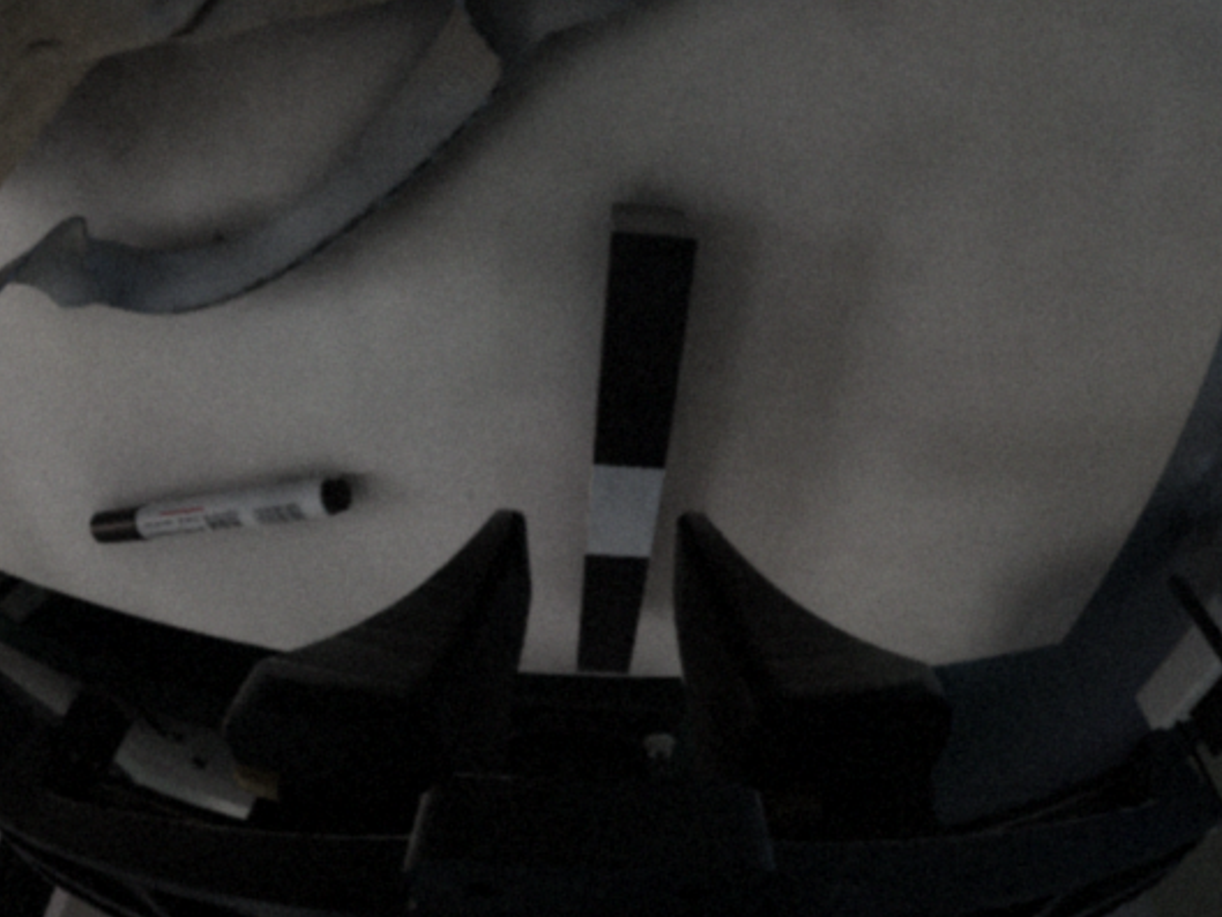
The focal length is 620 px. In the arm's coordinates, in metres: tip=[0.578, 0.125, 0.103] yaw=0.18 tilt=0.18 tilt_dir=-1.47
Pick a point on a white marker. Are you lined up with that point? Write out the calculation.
White marker: at (155, 516)
Where the gripper would land: (604, 471)
Offset right in the picture ≈ -0.170 m
Offset up in the picture ≈ -0.043 m
Picture right, in the arm's axes = (cos(yaw), sin(yaw)) = (cos(0.18), sin(0.18)) = (0.984, 0.179)
Picture up, in the arm's axes = (-sin(yaw), cos(yaw)) = (-0.179, 0.984)
Move = offset right · picture right + offset up · picture up = -0.170 · (0.984, 0.179) + (-0.043) · (-0.179, 0.984) = (-0.160, -0.073) m
Target = tip + move = (0.578, 0.125) + (-0.160, -0.073) = (0.418, 0.052) m
Length of the move = √((-0.160)² + (-0.073)²) = 0.176 m
Lined up (within 0.02 m)? 0.176 ≥ 0.02, so no
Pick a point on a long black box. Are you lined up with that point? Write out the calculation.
Long black box: at (650, 248)
Where the gripper would land: (604, 471)
Offset right in the picture ≈ 0.010 m
Offset up in the picture ≈ 0.055 m
Picture right, in the arm's axes = (cos(yaw), sin(yaw)) = (cos(0.18), sin(0.18)) = (0.984, 0.179)
Picture up, in the arm's axes = (-sin(yaw), cos(yaw)) = (-0.179, 0.984)
Move = offset right · picture right + offset up · picture up = 0.010 · (0.984, 0.179) + 0.055 · (-0.179, 0.984) = (0.000, 0.056) m
Target = tip + move = (0.578, 0.125) + (0.000, 0.056) = (0.578, 0.181) m
Length of the move = √(0.000² + 0.056²) = 0.056 m
Lined up (within 0.02 m)? 0.056 ≥ 0.02, so no
